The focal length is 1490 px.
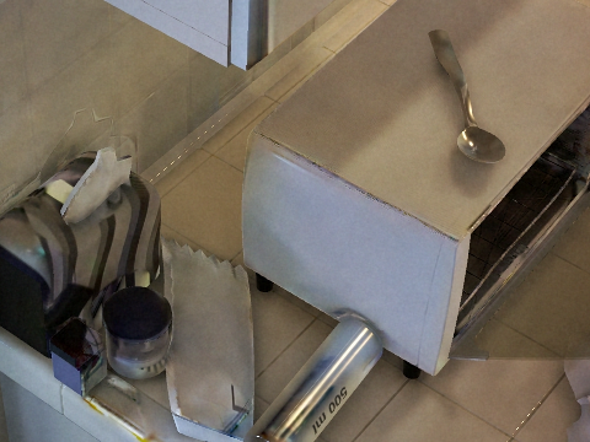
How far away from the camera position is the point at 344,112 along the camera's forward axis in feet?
4.46

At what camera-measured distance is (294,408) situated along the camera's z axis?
131.5 centimetres

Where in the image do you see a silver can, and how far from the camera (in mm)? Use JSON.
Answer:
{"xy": [280, 421], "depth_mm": 1304}

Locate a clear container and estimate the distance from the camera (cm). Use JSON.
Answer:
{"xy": [156, 350], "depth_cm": 136.5}

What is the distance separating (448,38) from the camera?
143.8 centimetres

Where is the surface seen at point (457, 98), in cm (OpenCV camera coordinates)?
(15.0, -11.3, 138.1)

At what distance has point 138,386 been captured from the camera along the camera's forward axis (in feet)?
4.54

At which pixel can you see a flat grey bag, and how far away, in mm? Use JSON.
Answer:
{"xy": [225, 388], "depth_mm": 1351}

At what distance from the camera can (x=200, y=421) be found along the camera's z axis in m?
1.33

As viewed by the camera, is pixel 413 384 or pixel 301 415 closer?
pixel 301 415

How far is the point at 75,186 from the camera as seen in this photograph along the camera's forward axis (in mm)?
1348

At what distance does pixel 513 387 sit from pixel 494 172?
0.722ft

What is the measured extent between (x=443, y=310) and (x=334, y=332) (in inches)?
4.73

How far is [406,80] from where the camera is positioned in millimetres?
1395

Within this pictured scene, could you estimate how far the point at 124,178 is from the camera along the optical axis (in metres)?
1.38

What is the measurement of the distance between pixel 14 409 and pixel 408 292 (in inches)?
17.83

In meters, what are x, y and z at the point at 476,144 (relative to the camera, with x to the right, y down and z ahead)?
(0.162, -0.069, 1.338)

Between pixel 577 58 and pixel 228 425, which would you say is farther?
pixel 577 58

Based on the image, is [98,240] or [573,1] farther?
[573,1]

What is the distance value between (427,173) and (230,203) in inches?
11.94

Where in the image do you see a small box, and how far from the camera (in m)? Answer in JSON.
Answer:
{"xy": [74, 370], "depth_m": 1.349}
